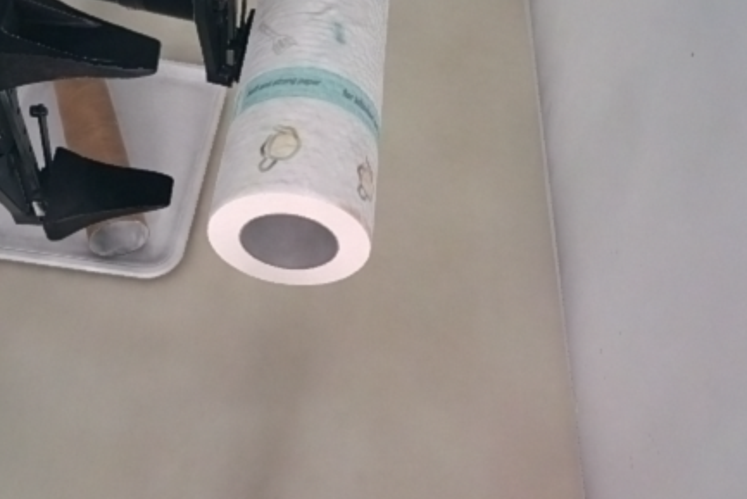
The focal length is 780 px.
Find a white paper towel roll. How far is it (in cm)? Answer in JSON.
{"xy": [295, 56], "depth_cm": 40.2}
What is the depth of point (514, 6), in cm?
95.2
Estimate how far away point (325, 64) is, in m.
0.400
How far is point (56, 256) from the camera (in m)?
0.658
